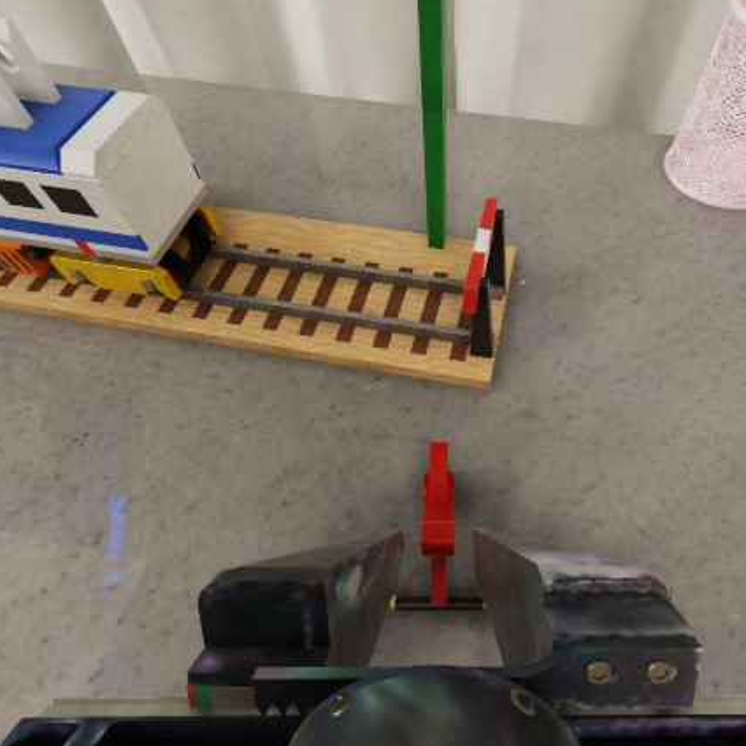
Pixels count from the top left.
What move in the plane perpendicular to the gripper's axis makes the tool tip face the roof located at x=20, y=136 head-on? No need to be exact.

18 centimetres to the left; 16 centimetres up

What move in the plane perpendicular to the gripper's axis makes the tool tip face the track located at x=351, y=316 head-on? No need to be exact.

5 centimetres to the left; 8 centimetres up

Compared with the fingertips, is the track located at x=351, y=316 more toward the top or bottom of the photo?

top

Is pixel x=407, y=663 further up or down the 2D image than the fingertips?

down

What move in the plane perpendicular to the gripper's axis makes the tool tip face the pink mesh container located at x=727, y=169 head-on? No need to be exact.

21 centimetres to the right; 18 centimetres up

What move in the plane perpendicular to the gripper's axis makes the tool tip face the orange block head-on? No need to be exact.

23 centimetres to the left; 12 centimetres up

